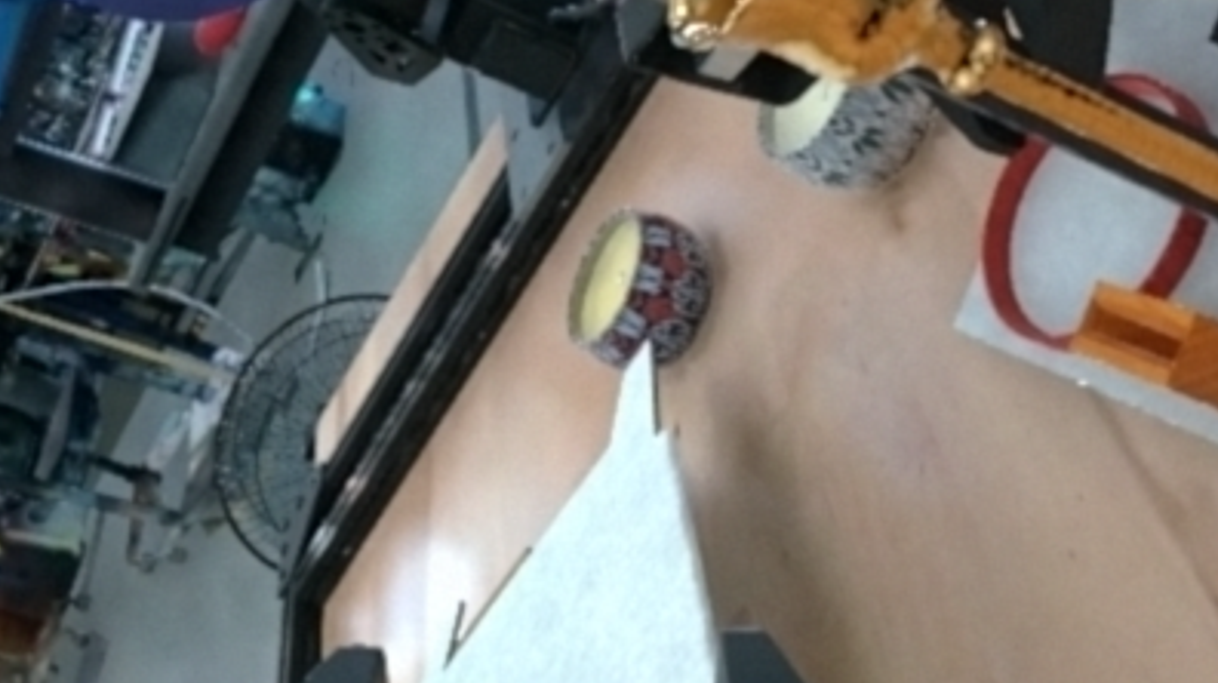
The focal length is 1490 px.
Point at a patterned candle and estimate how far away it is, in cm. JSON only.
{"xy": [653, 287], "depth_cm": 54.6}
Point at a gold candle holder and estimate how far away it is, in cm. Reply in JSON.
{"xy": [881, 1], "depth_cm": 20.3}
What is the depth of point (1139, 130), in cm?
22.8
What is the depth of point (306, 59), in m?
1.069
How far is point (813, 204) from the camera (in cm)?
52.2
